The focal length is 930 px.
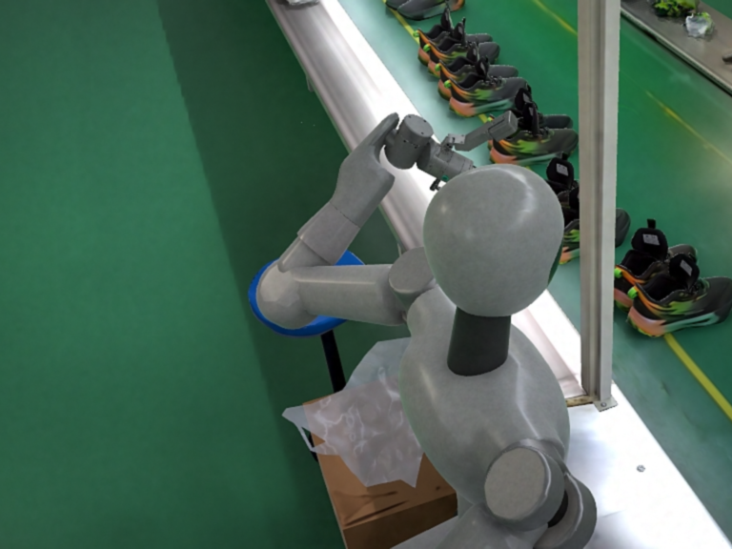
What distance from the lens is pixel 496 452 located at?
117.4 centimetres

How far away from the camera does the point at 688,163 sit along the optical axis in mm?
2368

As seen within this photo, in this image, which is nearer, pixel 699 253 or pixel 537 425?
pixel 537 425

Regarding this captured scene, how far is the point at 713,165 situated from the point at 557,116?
0.430m

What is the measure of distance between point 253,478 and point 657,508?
1436 millimetres

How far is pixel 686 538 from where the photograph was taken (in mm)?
1508

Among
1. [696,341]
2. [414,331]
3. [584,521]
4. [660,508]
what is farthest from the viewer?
[696,341]

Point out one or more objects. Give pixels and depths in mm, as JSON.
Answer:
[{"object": "post", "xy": [595, 111], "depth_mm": 1386}]

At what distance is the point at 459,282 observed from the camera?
114.2 cm

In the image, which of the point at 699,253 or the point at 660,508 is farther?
the point at 699,253

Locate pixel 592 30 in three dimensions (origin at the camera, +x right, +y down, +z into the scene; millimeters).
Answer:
(317, -341, 1303)

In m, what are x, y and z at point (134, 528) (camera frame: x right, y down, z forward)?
(-0.652, 0.717, 2.650)

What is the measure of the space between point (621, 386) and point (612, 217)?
0.458 metres

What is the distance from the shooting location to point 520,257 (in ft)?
3.664

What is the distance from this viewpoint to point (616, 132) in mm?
1399

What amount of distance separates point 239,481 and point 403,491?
2.227 feet

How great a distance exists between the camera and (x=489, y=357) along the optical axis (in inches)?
48.66

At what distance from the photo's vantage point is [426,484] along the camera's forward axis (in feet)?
7.327
